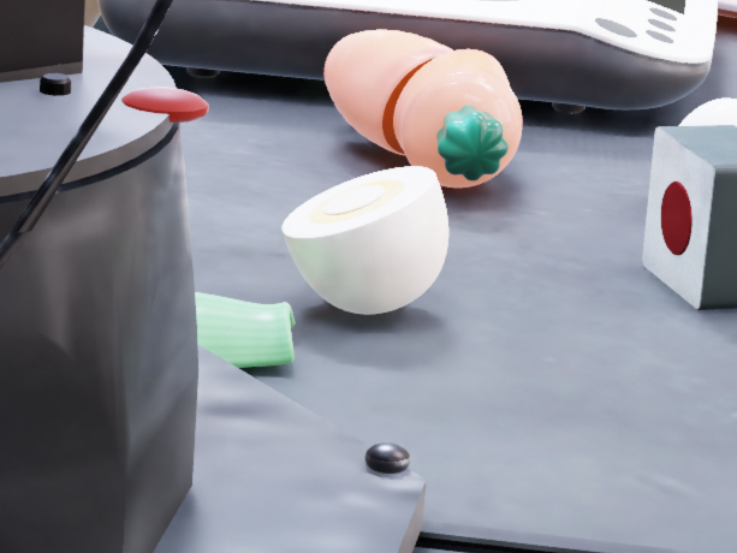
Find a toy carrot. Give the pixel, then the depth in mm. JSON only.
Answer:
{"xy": [457, 135], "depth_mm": 781}

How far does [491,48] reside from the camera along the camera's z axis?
861 mm

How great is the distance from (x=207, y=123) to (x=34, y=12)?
0.366 m

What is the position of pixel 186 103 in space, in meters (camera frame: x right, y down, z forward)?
(-0.029, -0.028, 0.481)

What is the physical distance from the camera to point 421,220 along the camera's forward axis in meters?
0.689

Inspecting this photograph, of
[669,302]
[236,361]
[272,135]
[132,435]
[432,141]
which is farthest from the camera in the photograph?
[272,135]

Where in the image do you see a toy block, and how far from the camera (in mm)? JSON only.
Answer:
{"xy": [694, 237], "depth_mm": 725}

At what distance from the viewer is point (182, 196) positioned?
0.492m

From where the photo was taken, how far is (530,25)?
2.810 ft

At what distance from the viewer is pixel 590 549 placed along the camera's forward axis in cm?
53.6

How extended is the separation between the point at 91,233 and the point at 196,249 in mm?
289

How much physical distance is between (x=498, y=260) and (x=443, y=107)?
2.26 inches

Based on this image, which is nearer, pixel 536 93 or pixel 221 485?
pixel 221 485

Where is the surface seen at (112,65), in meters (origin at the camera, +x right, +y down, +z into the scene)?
(-0.043, -0.035, 0.505)

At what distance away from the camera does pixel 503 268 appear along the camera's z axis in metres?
0.747

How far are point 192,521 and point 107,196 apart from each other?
0.076 metres

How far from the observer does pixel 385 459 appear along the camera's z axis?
0.536 m

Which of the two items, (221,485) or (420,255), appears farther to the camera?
(420,255)

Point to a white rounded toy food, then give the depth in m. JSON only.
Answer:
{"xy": [355, 269], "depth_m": 0.687}

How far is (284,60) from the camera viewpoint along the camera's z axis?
875 millimetres
